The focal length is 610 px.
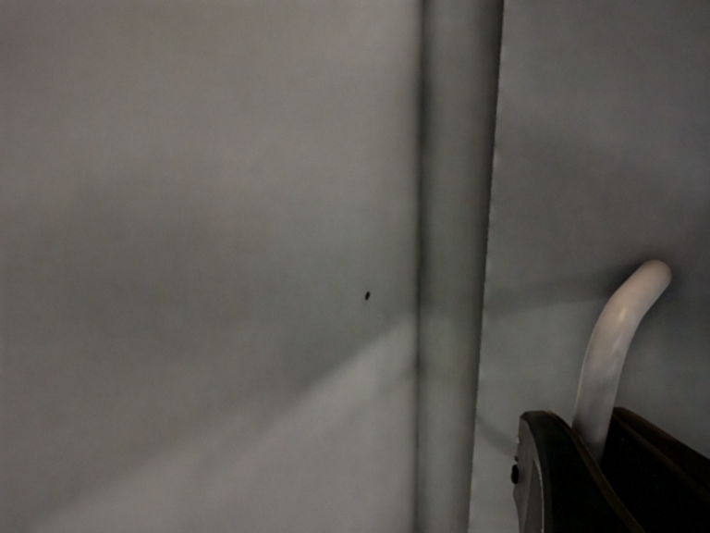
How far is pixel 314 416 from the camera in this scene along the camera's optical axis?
5.70 inches

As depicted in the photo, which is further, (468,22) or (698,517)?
(468,22)

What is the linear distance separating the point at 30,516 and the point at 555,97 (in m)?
0.116

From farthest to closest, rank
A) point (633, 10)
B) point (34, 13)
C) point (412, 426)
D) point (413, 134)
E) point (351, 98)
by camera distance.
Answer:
point (412, 426) → point (413, 134) → point (351, 98) → point (633, 10) → point (34, 13)

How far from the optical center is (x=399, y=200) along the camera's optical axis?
15.1cm

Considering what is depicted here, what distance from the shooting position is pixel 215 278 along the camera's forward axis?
10.9cm

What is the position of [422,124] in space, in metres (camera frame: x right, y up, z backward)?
(0.017, 0.035, -0.151)

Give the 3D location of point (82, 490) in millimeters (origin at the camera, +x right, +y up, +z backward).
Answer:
(-44, -36, -98)

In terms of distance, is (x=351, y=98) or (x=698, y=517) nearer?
(x=698, y=517)

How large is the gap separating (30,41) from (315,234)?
6.5 centimetres

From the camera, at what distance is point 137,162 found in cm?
9.1

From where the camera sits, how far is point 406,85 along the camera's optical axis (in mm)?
142

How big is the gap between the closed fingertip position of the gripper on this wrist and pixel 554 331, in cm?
2.8

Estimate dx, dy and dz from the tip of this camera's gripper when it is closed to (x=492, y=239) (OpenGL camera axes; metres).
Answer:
(-0.011, 0.043, -0.019)

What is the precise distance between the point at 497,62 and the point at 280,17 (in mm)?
51

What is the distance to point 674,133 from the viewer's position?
0.109 m

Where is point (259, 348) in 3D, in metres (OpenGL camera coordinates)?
(-0.019, -0.017, -0.123)

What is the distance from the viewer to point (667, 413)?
0.422 ft

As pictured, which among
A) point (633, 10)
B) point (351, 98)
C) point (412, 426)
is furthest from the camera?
point (412, 426)

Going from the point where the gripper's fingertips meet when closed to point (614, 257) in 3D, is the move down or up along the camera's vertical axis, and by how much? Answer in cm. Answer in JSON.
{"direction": "up", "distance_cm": 3.8}

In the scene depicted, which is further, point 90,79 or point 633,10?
point 633,10

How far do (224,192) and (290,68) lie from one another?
2.6cm

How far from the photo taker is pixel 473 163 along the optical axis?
5.71 inches

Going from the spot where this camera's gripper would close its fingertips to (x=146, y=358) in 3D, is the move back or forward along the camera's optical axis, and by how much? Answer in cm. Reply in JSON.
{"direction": "back", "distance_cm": 2.0}

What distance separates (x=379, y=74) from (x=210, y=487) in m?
0.093

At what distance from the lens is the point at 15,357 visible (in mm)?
84
